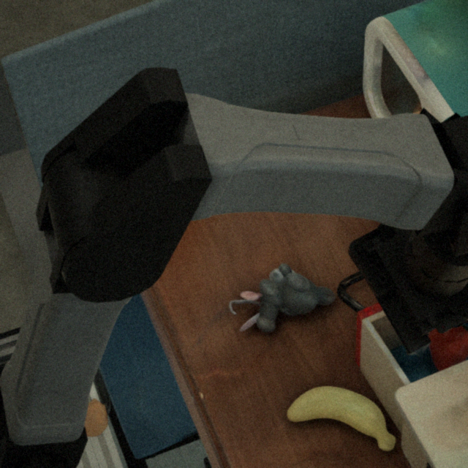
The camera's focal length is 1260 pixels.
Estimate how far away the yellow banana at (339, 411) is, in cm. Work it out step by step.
True span: about 8.1 cm
Edge pixels: (297, 398), (386, 426)
Span in the image = sqrt((386 - 297)^2 + (426 - 398)^2) = 93 px
Distance from the camera = focal length * true span / span in the image = 1260 * 8.1 / 93 = 109.7 cm
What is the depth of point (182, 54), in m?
1.283
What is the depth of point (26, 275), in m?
2.047
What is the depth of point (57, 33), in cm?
236.2
